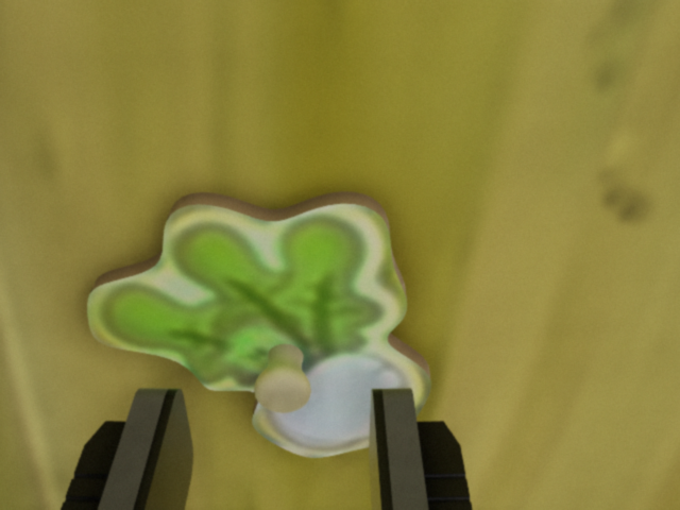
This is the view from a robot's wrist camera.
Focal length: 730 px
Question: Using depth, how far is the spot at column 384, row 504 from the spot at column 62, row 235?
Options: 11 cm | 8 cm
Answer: 8 cm

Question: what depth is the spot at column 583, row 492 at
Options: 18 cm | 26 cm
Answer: 18 cm

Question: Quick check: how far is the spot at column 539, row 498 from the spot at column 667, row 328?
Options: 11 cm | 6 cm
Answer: 6 cm

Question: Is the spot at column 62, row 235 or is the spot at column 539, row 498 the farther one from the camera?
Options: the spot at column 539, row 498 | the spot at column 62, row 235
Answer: the spot at column 539, row 498

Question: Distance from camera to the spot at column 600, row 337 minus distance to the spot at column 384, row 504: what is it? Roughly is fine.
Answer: 5 cm.

